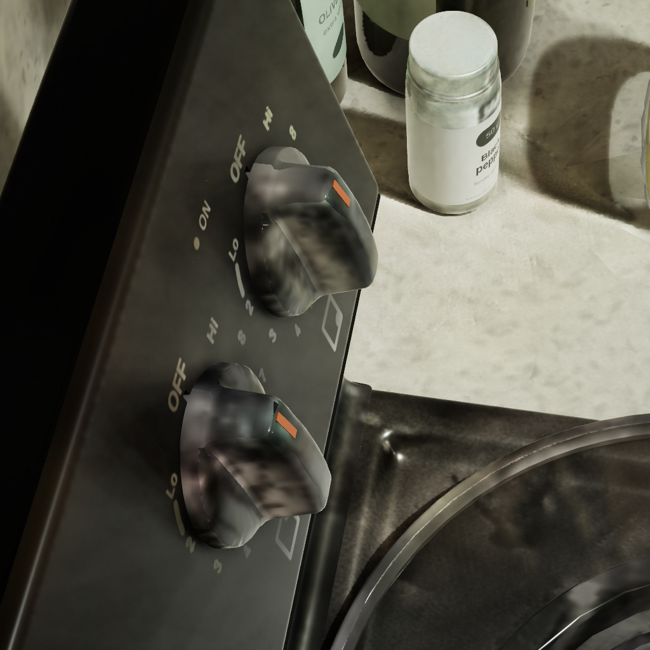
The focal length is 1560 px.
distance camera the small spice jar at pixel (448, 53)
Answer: 70.5 cm
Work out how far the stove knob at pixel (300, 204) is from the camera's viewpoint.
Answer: 43.5 cm
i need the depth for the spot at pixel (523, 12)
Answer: 78.7 cm
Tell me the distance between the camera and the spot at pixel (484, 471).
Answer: 63.7 cm
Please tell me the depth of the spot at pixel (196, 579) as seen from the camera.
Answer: 40.6 cm
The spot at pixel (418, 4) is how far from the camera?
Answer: 75.9 cm
